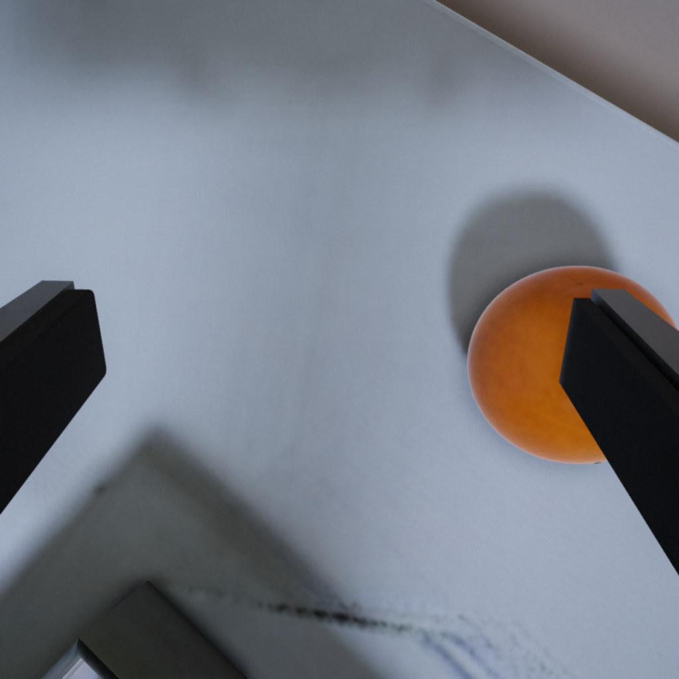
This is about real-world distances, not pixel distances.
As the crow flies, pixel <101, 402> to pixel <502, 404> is 10 centimeters.
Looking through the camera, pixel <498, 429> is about 14 centimeters away.
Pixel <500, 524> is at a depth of 16 centimeters.
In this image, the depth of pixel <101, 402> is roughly 17 centimeters.
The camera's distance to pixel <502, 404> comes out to 13 centimeters.
